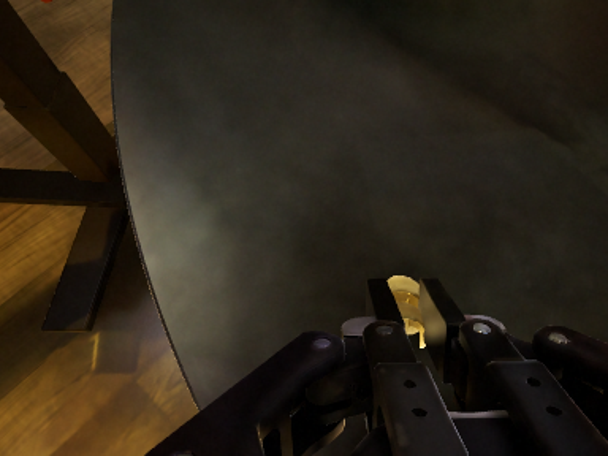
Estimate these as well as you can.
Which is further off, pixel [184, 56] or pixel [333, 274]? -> Pixel [184, 56].
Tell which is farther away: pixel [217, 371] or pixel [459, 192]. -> Pixel [459, 192].
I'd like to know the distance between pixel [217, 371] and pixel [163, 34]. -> Around 0.188 m.
